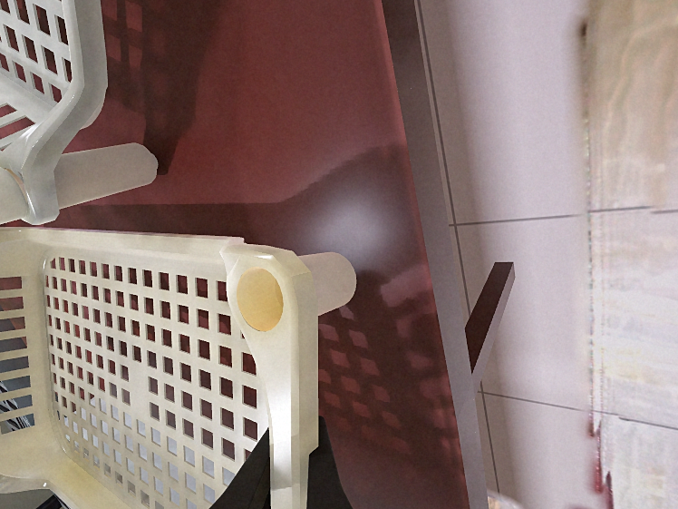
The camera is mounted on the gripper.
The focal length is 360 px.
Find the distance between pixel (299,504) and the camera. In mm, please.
I'd estimate 94 mm.
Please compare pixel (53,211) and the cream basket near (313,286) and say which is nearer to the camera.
The cream basket near (313,286) is the nearer one.
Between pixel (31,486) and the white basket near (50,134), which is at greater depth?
Pixel (31,486) is the farther one.
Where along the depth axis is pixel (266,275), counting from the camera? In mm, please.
107 mm.
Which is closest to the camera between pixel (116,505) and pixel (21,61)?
Pixel (21,61), it seems.
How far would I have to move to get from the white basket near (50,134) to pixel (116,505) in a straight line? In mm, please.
That's roughly 231 mm.
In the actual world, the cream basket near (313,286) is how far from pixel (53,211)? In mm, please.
Around 109 mm, point to point.
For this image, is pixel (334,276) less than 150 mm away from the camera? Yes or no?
yes
